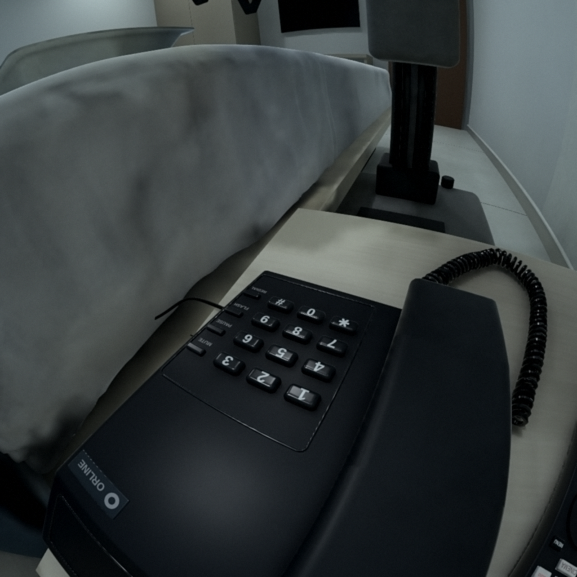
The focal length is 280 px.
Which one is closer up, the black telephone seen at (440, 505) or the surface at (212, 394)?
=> the black telephone seen at (440, 505)
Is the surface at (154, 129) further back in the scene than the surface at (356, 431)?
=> yes
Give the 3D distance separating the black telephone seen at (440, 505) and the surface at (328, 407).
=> 2.1 inches
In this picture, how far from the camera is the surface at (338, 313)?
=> 5.4 inches
